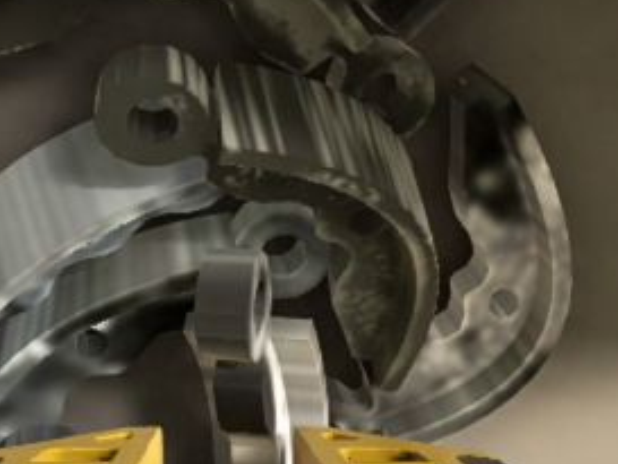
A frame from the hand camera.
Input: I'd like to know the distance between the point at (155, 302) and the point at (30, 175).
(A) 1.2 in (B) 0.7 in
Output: A
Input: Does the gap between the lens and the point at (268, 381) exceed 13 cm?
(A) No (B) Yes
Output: B
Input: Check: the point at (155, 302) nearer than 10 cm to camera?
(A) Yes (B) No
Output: B
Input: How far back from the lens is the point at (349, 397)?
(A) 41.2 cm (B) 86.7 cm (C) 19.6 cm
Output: C
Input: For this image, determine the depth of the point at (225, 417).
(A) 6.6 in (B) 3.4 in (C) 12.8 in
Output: A
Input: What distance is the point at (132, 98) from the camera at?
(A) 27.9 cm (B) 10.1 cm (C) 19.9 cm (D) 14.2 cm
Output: D
